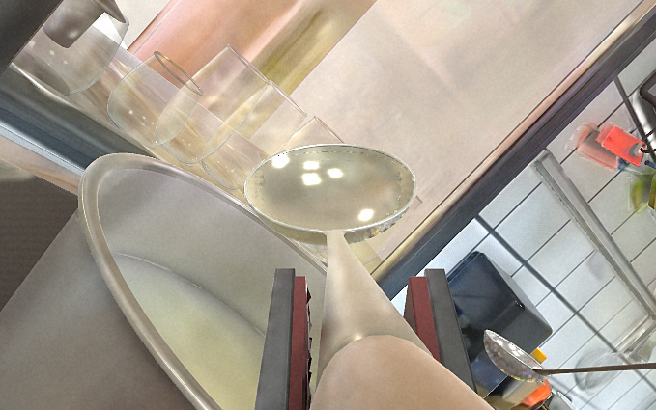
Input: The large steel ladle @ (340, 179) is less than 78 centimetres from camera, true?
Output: yep
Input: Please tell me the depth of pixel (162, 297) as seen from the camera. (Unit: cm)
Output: Measured from the camera, pixel (162, 297) is 51.0 centimetres away.
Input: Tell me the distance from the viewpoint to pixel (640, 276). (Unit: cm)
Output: Measured from the camera, pixel (640, 276) is 137.2 centimetres away.
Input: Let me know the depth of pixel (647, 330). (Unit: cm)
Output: The z-distance from the camera to pixel (647, 330) is 150.6 centimetres.
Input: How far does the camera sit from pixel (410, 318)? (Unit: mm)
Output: The range from the camera to pixel (410, 318) is 111 millimetres.
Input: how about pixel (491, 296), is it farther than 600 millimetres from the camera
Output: yep
